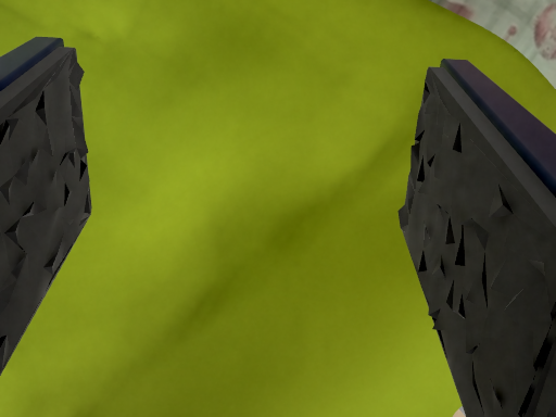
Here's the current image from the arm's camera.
Find the depth of the spot at pixel (68, 361). (in centimetres) 32 cm
Find the depth of the spot at pixel (319, 399). (in centimetres) 33 cm
Find the depth of the spot at pixel (540, 9). (in centimetres) 25 cm
Find the depth of the spot at pixel (3, 264). (in centimetres) 6 cm
Find the depth of the spot at pixel (92, 137). (in centimetres) 26 cm
Find the depth of the spot at pixel (525, 338). (in centimetres) 5 cm
what is distance of the spot at pixel (242, 83) to the camera
(in centimetres) 27 cm
